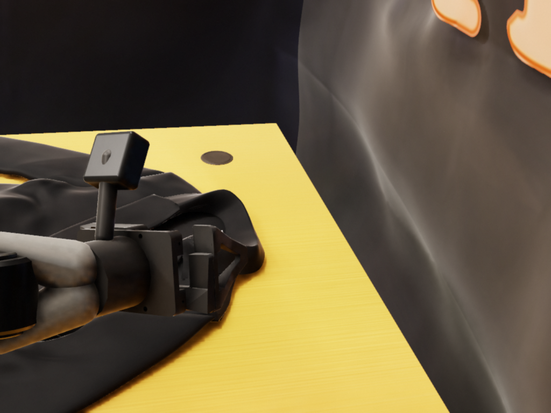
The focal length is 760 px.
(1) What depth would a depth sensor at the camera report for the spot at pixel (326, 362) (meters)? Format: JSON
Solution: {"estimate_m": 0.91}
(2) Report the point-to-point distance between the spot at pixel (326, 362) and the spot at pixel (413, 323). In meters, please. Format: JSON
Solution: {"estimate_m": 0.57}
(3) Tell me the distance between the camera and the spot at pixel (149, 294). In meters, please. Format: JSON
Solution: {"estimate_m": 0.59}
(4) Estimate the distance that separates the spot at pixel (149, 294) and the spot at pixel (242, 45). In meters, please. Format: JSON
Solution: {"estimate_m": 1.39}
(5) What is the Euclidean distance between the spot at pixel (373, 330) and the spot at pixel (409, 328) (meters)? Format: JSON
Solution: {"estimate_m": 0.50}
